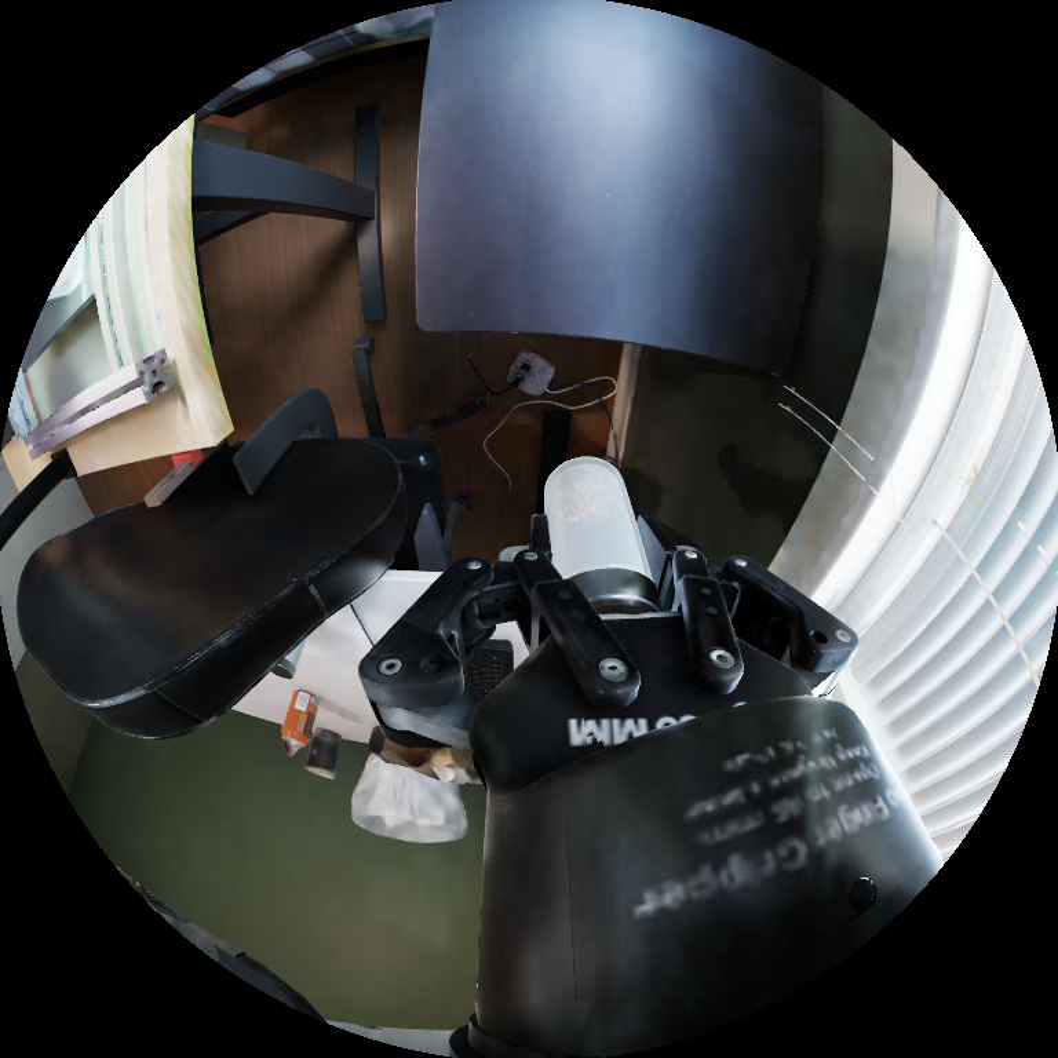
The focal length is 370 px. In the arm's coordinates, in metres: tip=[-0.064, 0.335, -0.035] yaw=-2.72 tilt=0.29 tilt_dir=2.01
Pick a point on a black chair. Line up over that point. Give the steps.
Black chair: at (269, 531)
Going straight down, the gripper lands at: (583, 497)
Gap right in the image ≈ -0.322 m
Gap up in the image ≈ -0.120 m
Image right, in the arm's axes = (cos(yaw), sin(yaw)) = (cos(-2.72), sin(-2.72)) = (-0.912, -0.409)
Image up, in the arm's axes = (-sin(yaw), cos(yaw)) = (0.409, -0.912)
Move = gap right × image right + gap up × image up = -0.322 × (-0.912, -0.409) + (-0.120) × (0.409, -0.912) = (0.245, 0.241) m
Target = tip + move = (-0.064, 0.335) + (0.245, 0.241) = (0.181, 0.576) m
Distance to move = √(0.245² + 0.241²) = 0.344 m
Lined up to begin with (within 0.02 m)? 0.344 ≥ 0.02, so no
